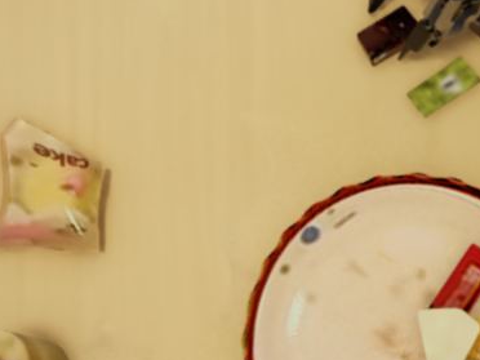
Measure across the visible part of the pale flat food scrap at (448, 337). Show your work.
True size ≈ 3.6 cm
Edge pixels: (422, 339), (477, 336)
Apparent size = √((477 − 422)² + (339 − 336)²) = 55 px
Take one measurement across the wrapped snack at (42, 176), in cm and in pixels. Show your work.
True size ≈ 8.3 cm
Edge pixels: (38, 247), (46, 134)
Apparent size = √((46 − 38)² + (247 − 134)²) = 113 px
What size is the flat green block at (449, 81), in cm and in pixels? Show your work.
True size ≈ 5.1 cm
Edge pixels: (415, 105), (471, 68)
Apparent size = √((471 − 415)² + (105 − 68)²) = 67 px
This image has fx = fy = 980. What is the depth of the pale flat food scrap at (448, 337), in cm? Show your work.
Depth = focal length × true size ÷ apparent size = 980 × 3.6 ÷ 55 = 64.1 cm
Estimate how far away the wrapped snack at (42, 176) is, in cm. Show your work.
Depth = focal length × true size ÷ apparent size = 980 × 8.3 ÷ 113 = 72.0 cm
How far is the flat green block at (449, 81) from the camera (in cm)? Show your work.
Depth = focal length × true size ÷ apparent size = 980 × 5.1 ÷ 67 = 74.6 cm
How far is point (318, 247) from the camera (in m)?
0.683
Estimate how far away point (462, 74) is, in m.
0.742
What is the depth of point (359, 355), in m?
0.668
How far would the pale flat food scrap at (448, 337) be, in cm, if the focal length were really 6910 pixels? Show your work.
Depth = focal length × true size ÷ apparent size = 6910 × 3.6 ÷ 55 = 452.3 cm
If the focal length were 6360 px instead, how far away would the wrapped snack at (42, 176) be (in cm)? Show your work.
Depth = focal length × true size ÷ apparent size = 6360 × 8.3 ÷ 113 = 467.2 cm
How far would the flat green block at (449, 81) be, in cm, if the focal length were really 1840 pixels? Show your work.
Depth = focal length × true size ÷ apparent size = 1840 × 5.1 ÷ 67 = 140.1 cm
